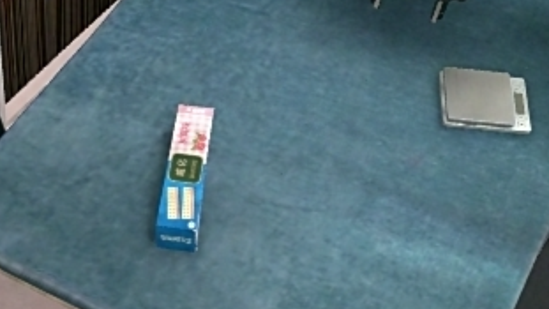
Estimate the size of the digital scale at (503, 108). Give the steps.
Real size ≈ 12.8 cm
Opposite edges: (439, 95), (527, 104)
Size in pixels = √((527 - 439)² + (104 - 95)²) = 88 px
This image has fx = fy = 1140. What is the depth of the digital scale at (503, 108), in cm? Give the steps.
Distance from the camera = focal length · real size / size in pixels = 1140 · 12.8 / 88 = 165.8 cm
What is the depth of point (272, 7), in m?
1.770
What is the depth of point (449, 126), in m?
1.640
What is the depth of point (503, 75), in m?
1.682
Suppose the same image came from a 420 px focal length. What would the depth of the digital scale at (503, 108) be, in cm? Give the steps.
Distance from the camera = focal length · real size / size in pixels = 420 · 12.8 / 88 = 61.1 cm
